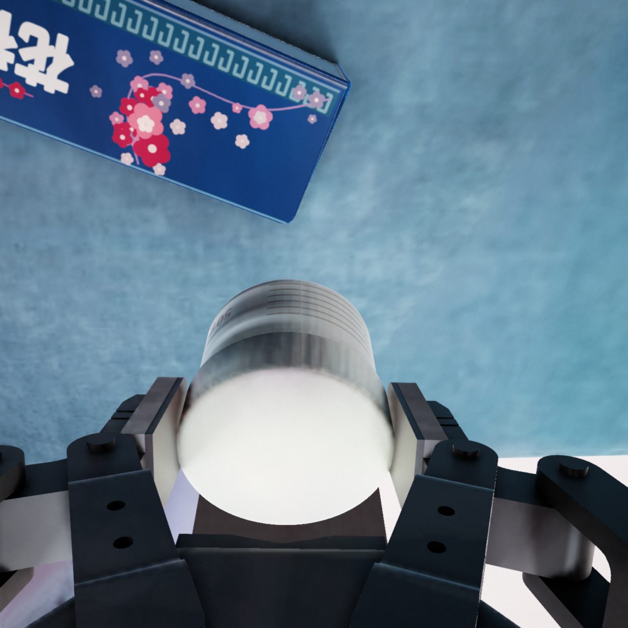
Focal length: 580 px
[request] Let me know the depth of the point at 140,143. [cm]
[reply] 19.4 centimeters
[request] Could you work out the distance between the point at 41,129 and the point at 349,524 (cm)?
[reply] 34.4 centimeters
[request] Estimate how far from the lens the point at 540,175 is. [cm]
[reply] 24.5 centimeters
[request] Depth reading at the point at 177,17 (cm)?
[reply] 17.6 centimeters
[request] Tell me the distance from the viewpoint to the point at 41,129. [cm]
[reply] 19.1 centimeters
